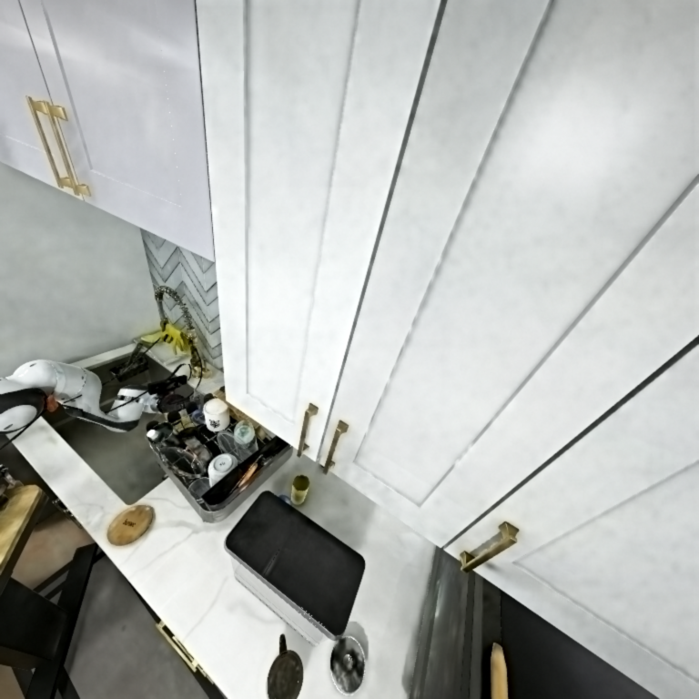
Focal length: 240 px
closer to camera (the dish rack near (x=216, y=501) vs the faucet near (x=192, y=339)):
the dish rack
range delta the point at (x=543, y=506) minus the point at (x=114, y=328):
-80.8 cm
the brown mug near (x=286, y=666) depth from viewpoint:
48.9 cm
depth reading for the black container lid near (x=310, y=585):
46.8 cm
